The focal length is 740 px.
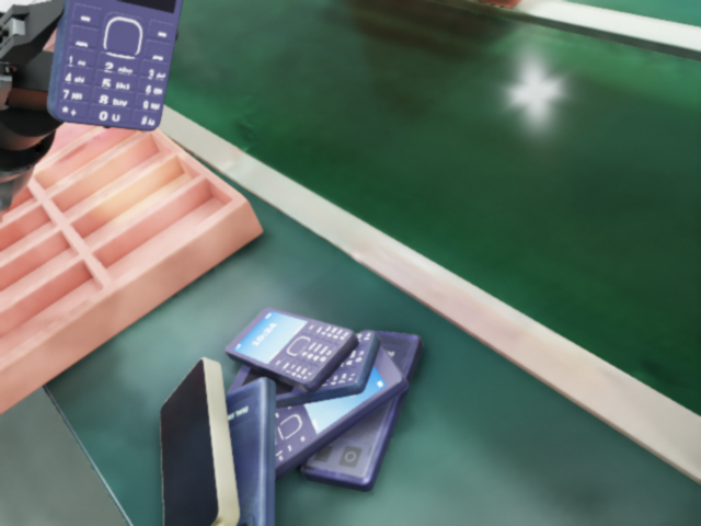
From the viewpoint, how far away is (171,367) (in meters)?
0.65

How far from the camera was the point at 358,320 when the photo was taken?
629mm

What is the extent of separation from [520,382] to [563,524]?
4.36 inches

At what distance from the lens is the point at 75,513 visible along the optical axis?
1.51 metres

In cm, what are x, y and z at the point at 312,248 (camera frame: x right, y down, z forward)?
(-3.7, -1.4, 71.6)

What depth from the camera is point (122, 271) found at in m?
0.74

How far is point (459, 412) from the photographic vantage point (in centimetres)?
53.4

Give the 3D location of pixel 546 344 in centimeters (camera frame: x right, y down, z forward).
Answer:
(14.5, 6.0, 54.8)

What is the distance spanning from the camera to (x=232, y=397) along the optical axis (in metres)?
0.56

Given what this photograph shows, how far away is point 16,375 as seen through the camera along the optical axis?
0.66m

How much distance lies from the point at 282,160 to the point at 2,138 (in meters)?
0.42

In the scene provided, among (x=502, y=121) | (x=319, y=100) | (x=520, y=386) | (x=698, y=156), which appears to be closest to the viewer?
(x=520, y=386)

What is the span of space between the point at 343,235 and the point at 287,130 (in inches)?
9.51

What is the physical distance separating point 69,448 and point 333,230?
1194 millimetres

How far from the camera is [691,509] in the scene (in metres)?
0.44

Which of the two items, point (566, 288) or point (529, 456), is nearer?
point (529, 456)

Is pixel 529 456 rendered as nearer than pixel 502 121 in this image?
Yes

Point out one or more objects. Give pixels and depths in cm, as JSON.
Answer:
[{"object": "beige rail", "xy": [585, 379], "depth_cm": 51.7}, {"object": "purple-blue phone", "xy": [275, 333], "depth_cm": 59.5}, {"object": "black phone", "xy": [187, 475], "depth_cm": 52.1}]
